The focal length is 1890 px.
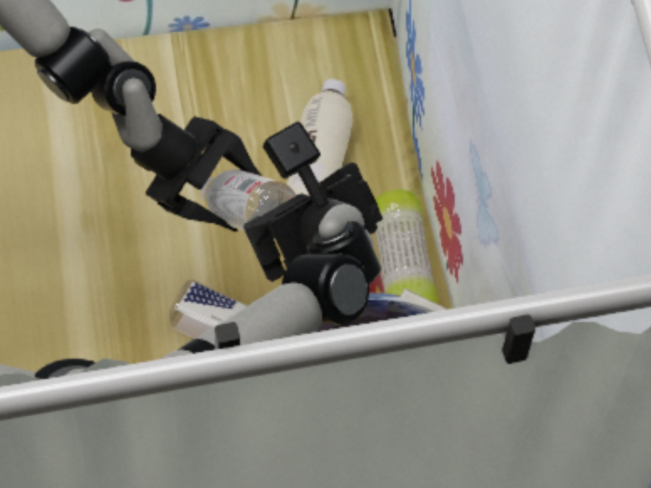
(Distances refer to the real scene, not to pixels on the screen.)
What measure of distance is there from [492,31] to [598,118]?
0.410m

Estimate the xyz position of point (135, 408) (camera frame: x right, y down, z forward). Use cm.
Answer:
(-12.2, 10.5, 120.6)

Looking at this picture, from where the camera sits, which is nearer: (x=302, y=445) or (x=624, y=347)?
(x=624, y=347)

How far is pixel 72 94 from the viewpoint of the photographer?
6.391 feet

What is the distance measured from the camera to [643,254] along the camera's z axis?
1359mm

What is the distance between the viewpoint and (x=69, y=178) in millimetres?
2439

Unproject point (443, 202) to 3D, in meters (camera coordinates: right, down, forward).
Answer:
(0.144, -0.051, 2.300)

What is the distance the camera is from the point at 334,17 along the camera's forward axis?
8.471 feet

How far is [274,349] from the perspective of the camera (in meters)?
1.135

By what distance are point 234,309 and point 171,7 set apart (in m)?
0.470

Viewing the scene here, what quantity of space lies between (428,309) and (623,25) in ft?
2.447

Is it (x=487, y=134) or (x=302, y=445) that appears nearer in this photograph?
(x=302, y=445)

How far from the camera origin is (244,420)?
1243 millimetres

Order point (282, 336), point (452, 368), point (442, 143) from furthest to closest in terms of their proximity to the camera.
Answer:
point (442, 143), point (282, 336), point (452, 368)

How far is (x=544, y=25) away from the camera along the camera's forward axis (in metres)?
1.584

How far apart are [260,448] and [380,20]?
4.525 feet

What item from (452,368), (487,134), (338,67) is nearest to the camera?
(452,368)

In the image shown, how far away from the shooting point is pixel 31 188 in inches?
95.63

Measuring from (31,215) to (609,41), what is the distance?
117.3cm

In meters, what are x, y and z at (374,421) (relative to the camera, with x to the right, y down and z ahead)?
(0.033, 0.118, 1.257)

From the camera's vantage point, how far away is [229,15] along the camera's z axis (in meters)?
2.559

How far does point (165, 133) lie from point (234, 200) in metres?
0.102

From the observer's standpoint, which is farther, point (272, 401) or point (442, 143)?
point (442, 143)
